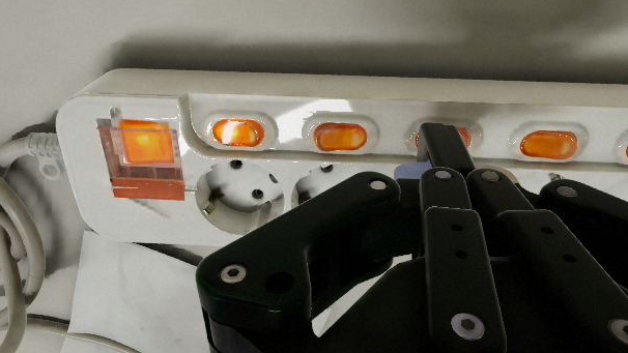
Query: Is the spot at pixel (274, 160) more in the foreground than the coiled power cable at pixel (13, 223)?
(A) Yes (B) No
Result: A
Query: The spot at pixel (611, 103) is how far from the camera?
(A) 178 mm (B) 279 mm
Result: A
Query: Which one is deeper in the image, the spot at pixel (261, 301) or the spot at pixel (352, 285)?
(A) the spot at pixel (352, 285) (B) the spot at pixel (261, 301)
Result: A
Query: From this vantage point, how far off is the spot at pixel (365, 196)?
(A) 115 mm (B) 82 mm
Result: A
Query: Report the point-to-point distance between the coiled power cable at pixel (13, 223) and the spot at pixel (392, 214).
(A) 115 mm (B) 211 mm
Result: B
